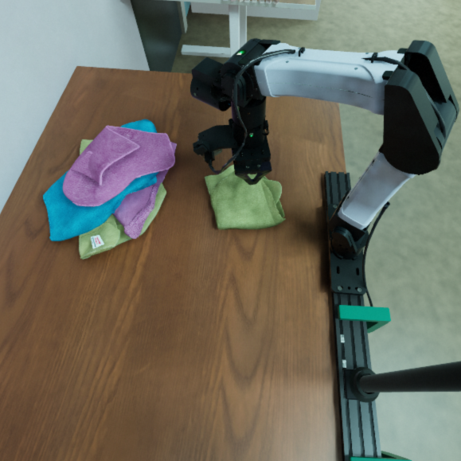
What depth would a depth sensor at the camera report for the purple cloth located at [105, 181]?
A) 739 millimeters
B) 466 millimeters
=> A) 739 millimeters
